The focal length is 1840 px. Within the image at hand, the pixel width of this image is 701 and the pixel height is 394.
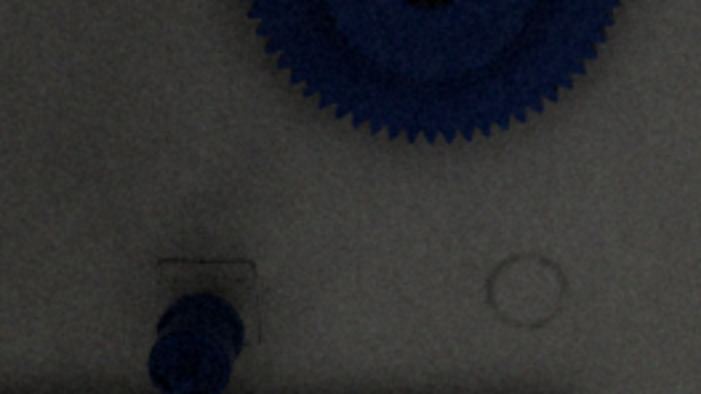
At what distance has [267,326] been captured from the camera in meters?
0.335

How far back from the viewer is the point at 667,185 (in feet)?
1.049

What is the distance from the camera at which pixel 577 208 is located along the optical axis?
32.3 centimetres

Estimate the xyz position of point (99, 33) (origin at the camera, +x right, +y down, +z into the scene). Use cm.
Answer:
(-4.2, -2.8, 31.9)

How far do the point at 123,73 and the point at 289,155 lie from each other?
0.031 metres

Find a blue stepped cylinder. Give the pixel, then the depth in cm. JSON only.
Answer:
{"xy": [198, 358], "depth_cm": 31.0}

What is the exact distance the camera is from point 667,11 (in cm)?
30.9

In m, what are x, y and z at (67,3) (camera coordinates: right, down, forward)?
(-0.047, -0.032, 0.318)

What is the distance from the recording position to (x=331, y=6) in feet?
0.962

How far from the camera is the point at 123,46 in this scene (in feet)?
1.048

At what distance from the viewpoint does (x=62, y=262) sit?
0.334 metres

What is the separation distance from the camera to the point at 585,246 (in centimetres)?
32.5
